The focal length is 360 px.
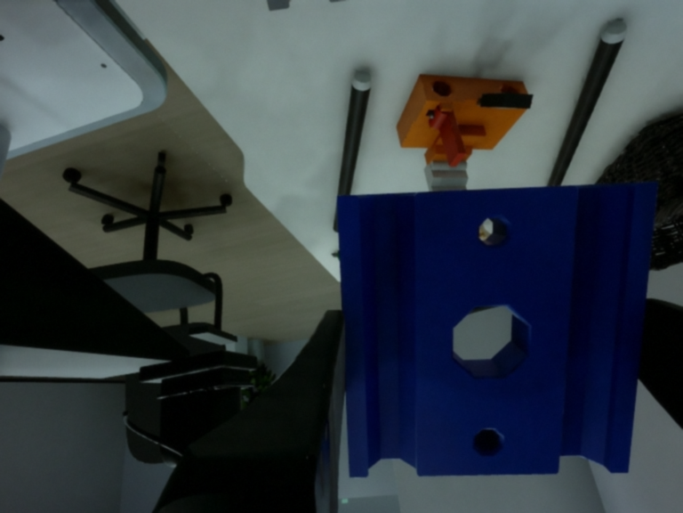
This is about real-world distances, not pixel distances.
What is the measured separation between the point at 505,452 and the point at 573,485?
153.2 cm

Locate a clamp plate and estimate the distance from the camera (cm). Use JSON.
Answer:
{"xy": [414, 307], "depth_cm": 10.7}

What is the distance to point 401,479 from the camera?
1376 millimetres

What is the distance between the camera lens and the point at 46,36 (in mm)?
475

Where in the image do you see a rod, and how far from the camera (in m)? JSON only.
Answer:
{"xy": [588, 99], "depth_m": 0.306}

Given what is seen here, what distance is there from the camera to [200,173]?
1.538 m

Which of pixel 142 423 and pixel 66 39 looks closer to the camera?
pixel 66 39

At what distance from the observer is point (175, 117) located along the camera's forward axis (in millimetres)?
1239

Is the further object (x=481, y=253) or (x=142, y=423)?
(x=142, y=423)

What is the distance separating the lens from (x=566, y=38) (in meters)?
0.264

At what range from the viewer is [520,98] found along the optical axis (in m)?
0.239

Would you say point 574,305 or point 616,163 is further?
point 616,163

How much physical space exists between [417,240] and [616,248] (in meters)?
0.059

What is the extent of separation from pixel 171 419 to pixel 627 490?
123.4cm

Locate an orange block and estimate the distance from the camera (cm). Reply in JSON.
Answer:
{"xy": [440, 108], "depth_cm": 26.9}

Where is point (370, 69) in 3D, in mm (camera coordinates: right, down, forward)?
(22, -139, 268)

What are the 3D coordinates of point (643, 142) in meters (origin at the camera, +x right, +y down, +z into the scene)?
(0.306, -0.116, 0.365)

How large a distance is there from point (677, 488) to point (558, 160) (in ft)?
2.791

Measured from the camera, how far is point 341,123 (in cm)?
31.6

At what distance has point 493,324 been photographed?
4.832ft
